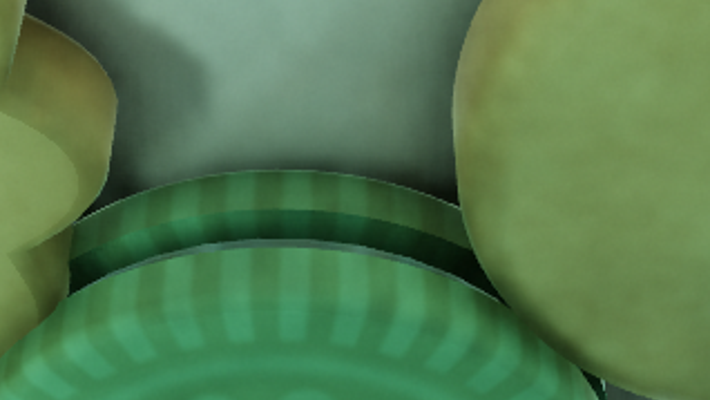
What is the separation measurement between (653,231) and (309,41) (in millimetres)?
21

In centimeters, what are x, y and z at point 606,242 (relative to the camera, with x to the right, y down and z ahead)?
(1.3, 0.2, 9.5)

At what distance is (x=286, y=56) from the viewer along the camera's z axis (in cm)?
9.9

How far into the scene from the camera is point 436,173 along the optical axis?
10.4cm

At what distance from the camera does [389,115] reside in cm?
10.1

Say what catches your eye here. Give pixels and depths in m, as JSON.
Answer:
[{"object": "round cookie", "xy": [675, 215], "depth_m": 0.094}]

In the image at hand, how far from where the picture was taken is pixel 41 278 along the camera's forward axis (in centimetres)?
9.9

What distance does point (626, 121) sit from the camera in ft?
0.296

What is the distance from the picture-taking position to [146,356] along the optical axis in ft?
0.321

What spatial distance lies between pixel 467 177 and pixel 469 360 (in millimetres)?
11

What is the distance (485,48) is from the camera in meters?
0.091

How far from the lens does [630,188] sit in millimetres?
93

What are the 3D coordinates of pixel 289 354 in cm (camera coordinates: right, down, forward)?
(-0.4, 0.8, 9.8)
